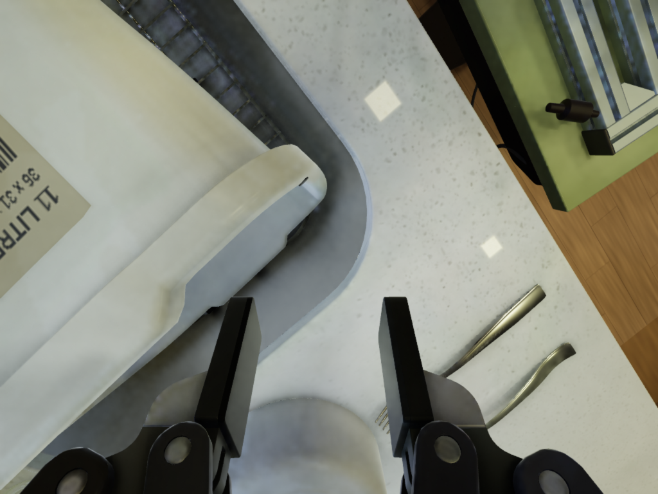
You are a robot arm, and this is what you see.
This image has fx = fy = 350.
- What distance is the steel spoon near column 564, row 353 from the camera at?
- Around 14.3 in.
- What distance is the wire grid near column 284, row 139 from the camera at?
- Around 18.9 in.
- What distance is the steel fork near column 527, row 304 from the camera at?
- Around 13.4 in.
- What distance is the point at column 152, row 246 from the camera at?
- Around 5.4 in.
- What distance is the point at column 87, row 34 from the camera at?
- Around 6.6 in.
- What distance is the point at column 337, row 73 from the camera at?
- Around 10.5 in.
